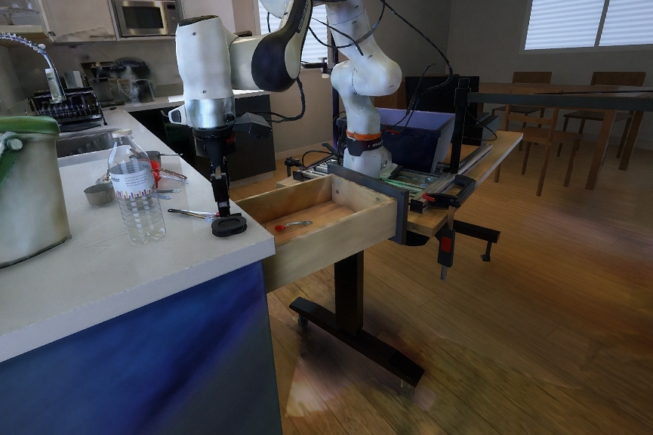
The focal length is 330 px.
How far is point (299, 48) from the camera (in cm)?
59.9
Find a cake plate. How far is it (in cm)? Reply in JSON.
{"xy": [26, 10], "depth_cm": 179.0}
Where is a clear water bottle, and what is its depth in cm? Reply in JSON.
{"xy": [127, 174], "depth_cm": 51.2}
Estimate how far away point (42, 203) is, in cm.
54.7
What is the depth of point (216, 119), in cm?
56.0
